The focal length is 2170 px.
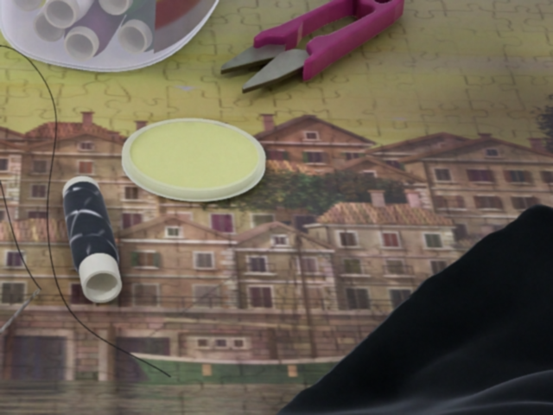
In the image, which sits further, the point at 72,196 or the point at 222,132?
the point at 222,132

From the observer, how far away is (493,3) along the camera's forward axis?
82.4 cm

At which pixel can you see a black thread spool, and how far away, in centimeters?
[86,223], 65.3 centimeters

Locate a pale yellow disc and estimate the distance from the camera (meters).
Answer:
(219, 164), 0.705 meters

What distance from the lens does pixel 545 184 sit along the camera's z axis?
716 mm

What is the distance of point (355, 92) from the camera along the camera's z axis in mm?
759

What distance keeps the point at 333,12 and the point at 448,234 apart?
0.141m

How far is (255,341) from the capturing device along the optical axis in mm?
631

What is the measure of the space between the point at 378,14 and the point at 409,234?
0.431ft

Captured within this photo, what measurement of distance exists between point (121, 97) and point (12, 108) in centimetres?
3.8

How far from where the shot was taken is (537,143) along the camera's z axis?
2.420ft

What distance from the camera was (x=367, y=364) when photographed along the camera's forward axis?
1.968 ft

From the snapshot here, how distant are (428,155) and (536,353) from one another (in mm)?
129

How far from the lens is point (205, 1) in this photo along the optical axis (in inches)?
30.61

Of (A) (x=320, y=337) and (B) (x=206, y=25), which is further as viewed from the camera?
(B) (x=206, y=25)

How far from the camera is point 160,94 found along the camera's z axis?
0.749m

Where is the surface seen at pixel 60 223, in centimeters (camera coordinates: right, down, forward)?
(-6.7, 0.5, 67.7)

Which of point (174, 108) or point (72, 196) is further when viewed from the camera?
point (174, 108)

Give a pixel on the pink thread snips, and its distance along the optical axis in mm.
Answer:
(279, 61), 760 mm

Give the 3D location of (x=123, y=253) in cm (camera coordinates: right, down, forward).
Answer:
(-4.7, 1.4, 66.5)
